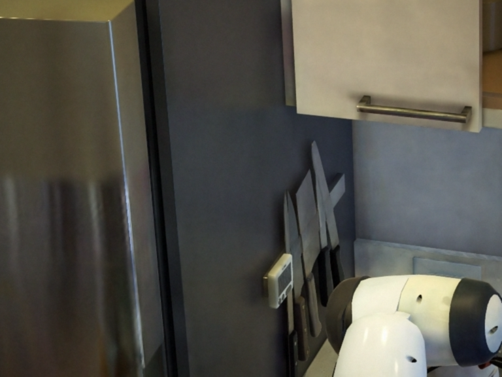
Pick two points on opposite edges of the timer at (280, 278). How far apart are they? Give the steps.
Physical span ≈ 7.2 cm
Opposite edges: (280, 258), (280, 304)
Span in the image = 304 - 258 = 46 px
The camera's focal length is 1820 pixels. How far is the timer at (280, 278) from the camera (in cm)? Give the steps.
Depth = focal length × physical span / span in the image = 1820 × 7.2 / 46 = 284.9 cm
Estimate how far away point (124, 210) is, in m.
2.365
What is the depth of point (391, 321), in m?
2.061
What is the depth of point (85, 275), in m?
2.422
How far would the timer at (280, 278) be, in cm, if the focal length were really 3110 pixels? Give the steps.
Depth = focal length × physical span / span in the image = 3110 × 7.2 / 46 = 486.8 cm
